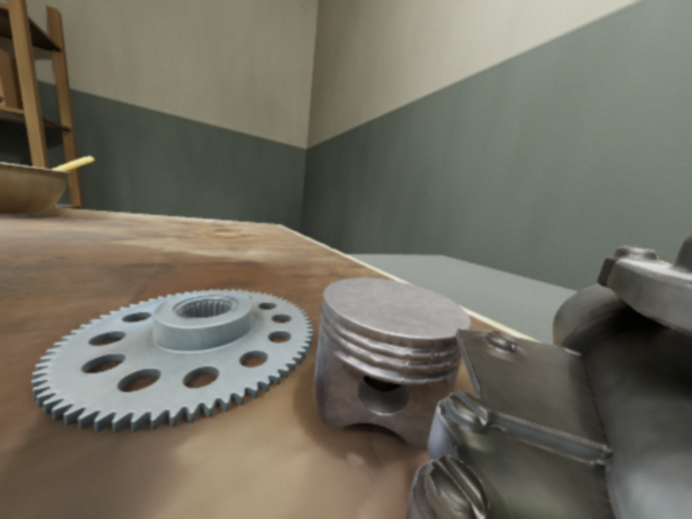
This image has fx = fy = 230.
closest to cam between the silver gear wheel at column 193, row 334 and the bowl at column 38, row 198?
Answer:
The silver gear wheel
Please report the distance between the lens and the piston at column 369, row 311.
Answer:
7.2 centimeters
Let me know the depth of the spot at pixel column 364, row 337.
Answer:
6.4 centimeters
